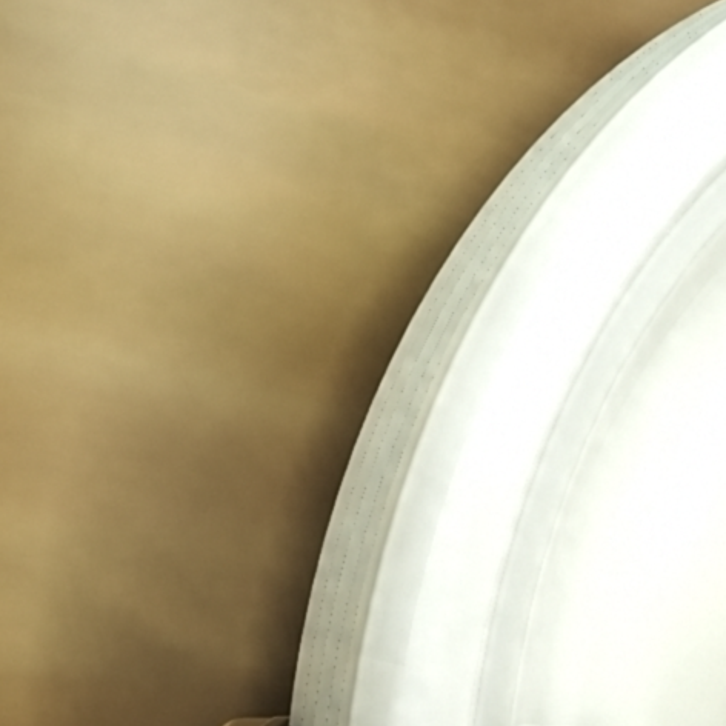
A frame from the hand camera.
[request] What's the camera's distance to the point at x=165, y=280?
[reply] Around 15.8 cm
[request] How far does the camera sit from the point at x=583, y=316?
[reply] Around 13.2 cm
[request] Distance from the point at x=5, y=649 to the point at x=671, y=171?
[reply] Around 6.8 cm
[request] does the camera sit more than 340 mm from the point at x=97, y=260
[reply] No
